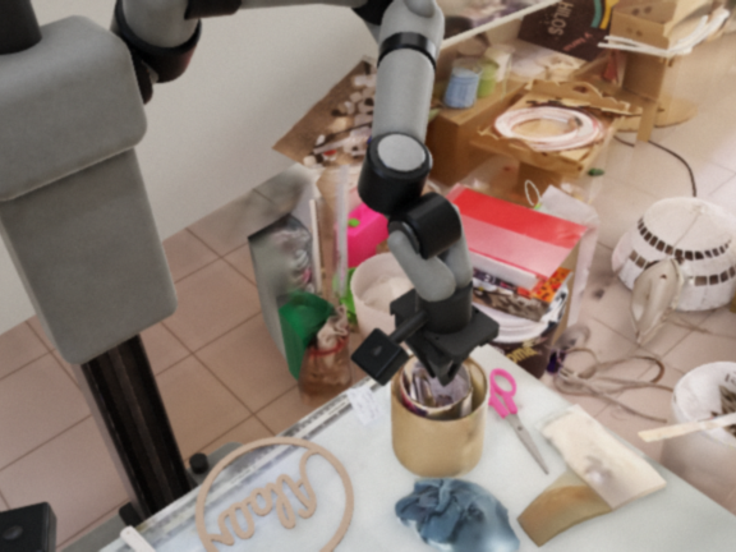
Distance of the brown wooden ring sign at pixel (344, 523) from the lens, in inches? Around 34.7 in.
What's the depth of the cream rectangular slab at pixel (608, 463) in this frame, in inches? It's about 35.8 in away.
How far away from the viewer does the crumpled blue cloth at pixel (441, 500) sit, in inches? It's 33.9 in away.
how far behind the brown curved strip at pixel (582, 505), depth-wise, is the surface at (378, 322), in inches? Something like 42.1 in.
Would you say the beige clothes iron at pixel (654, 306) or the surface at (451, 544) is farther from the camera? The beige clothes iron at pixel (654, 306) is the farther one.
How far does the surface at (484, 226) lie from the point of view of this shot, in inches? Somewhere near 76.2 in.
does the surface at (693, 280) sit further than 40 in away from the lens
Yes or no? Yes
